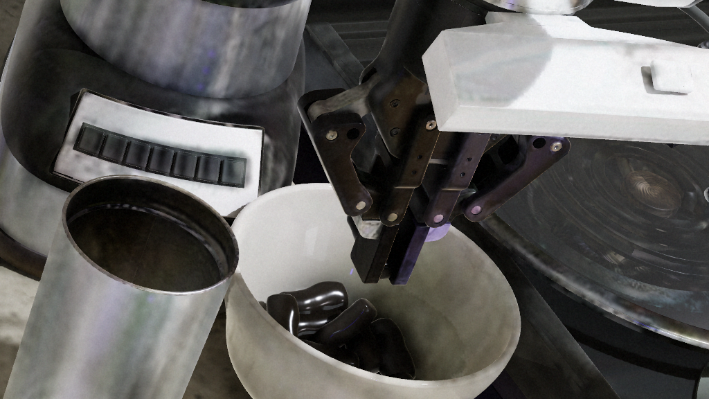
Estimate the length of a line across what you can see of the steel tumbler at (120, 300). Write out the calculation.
Actual span ≈ 7.7 cm
Edge pixels: (41, 276), (210, 329)
Apparent span = √((210 - 41)² + (329 - 276)²) = 177 px
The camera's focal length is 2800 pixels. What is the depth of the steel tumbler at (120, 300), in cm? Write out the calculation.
Distance from the camera = focal length · actual span / apparent span = 2800 · 7.7 / 177 = 121.8 cm
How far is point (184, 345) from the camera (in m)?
1.214
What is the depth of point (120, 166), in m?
1.441
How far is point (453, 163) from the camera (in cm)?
127.1
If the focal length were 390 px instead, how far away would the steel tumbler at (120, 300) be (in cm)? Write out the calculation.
Distance from the camera = focal length · actual span / apparent span = 390 · 7.7 / 177 = 17.0 cm
